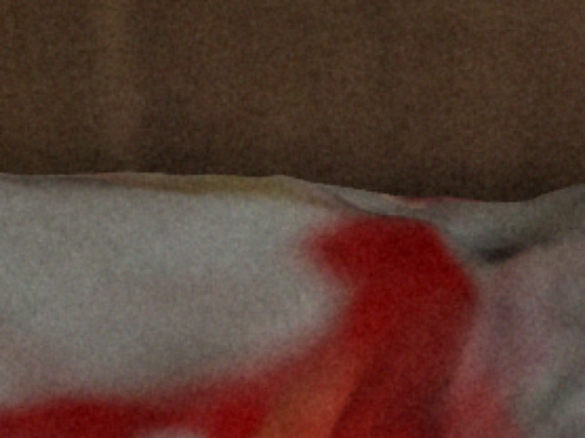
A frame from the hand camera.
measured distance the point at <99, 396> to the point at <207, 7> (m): 0.04
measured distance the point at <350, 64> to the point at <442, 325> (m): 0.03
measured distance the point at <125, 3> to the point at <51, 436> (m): 0.05
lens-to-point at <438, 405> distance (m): 0.09
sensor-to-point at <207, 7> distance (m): 0.11
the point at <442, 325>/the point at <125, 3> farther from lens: point at <125, 3>
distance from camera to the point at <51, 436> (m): 0.08
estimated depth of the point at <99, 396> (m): 0.08
